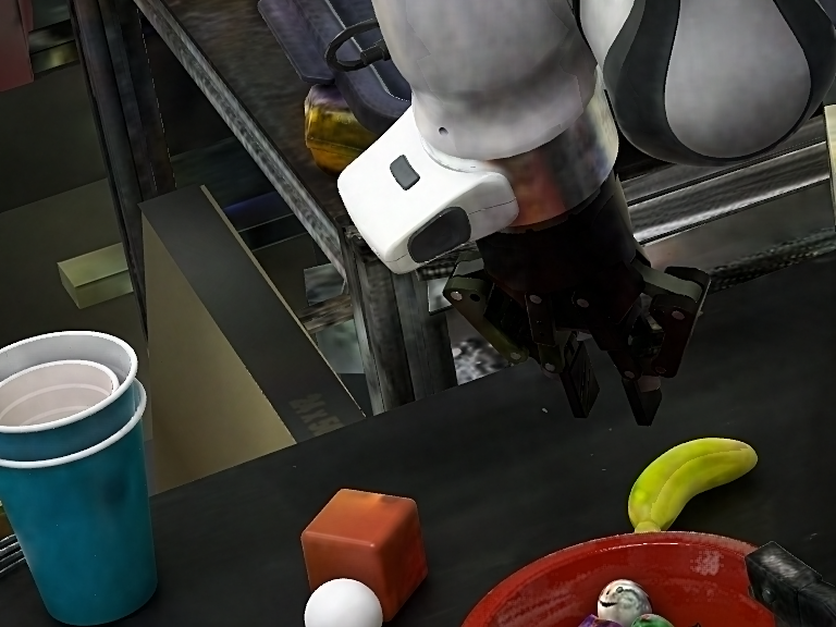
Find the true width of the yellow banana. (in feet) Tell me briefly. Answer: 0.1 feet
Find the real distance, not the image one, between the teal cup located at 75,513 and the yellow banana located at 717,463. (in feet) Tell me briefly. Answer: About 1.1 feet, straight-line.
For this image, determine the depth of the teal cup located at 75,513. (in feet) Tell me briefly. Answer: Estimated at 5.3 feet.
